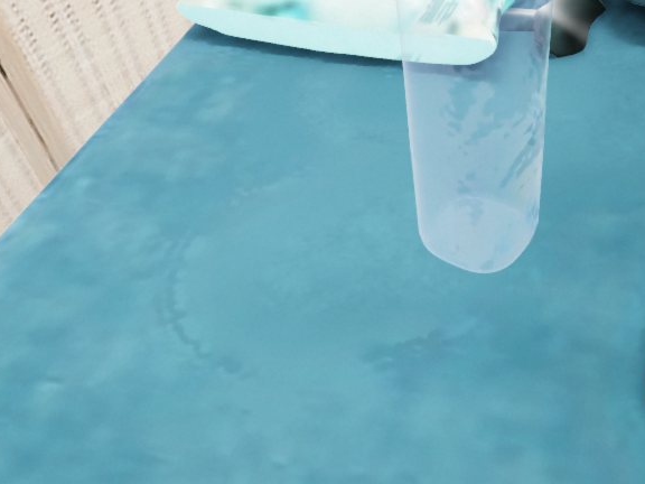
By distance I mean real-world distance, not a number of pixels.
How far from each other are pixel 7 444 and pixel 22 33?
0.782m

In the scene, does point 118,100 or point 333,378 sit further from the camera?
point 118,100

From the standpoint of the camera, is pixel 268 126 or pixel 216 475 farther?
pixel 268 126

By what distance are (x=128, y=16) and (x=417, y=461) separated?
924 millimetres

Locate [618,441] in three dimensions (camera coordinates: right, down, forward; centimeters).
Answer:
(10.5, 7.1, 25.7)

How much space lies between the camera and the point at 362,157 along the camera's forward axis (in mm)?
384

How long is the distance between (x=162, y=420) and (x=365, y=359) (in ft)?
0.277

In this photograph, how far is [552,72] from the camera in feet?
1.334

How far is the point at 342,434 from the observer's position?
0.277 meters

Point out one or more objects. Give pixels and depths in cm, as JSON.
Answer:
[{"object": "clear bottle", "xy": [486, 64], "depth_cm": 23.8}]

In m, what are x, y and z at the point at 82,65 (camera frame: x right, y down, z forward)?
(-0.332, -0.244, 1.029)

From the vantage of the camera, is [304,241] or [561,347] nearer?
[561,347]

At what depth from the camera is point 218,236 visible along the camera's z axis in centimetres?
36.1

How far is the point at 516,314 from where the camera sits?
30.1 cm

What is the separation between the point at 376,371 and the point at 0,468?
5.99 inches

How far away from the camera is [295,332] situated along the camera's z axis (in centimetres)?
31.4

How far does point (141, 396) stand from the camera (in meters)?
0.305

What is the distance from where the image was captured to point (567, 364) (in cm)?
28.1
